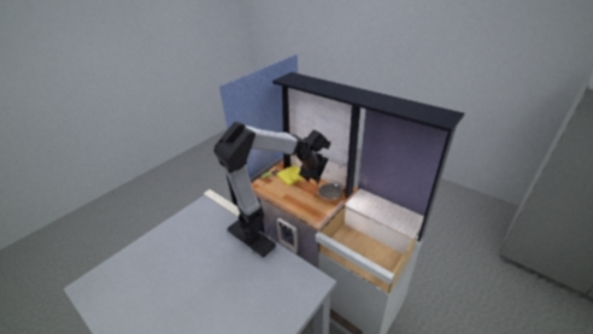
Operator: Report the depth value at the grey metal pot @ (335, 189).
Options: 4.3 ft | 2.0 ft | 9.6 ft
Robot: 4.3 ft
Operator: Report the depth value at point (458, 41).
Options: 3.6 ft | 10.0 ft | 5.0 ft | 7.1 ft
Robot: 7.1 ft
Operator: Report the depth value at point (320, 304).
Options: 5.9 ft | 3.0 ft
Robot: 3.0 ft
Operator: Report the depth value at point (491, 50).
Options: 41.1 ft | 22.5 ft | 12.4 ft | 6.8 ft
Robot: 6.8 ft
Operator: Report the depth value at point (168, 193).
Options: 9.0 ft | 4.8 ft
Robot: 9.0 ft
